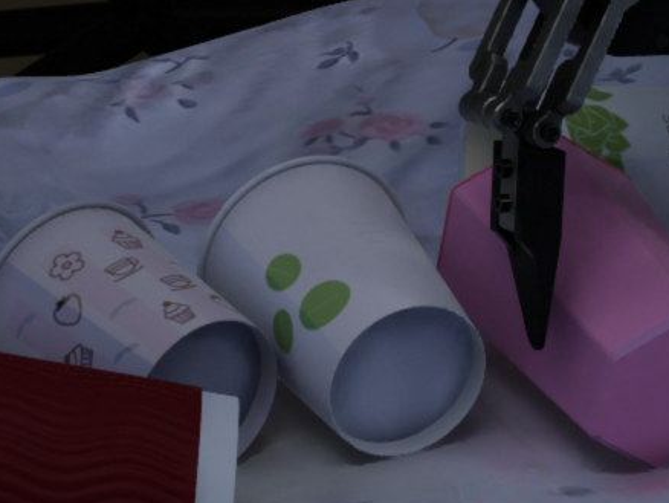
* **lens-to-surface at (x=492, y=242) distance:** 0.903m.
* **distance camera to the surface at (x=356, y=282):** 0.872m.
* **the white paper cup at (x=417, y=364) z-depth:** 0.878m.
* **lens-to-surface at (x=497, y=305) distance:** 0.904m.
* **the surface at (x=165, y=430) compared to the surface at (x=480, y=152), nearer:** The surface at (x=165, y=430).
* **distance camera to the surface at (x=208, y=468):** 0.788m.
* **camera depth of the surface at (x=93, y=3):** 2.429m.
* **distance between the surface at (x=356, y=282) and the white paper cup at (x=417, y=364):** 0.031m.
